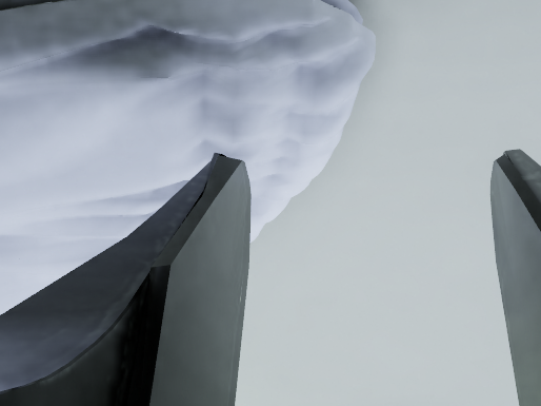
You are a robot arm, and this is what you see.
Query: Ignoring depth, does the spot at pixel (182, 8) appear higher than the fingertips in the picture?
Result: Yes.
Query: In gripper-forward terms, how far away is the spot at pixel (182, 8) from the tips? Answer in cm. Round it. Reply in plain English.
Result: Around 2 centimeters forward.
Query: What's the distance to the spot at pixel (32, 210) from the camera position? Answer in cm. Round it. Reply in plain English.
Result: That's 18 centimeters.
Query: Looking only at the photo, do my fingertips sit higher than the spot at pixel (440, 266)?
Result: Yes.
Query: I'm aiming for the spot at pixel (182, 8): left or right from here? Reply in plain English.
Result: Left, as far as I can tell.
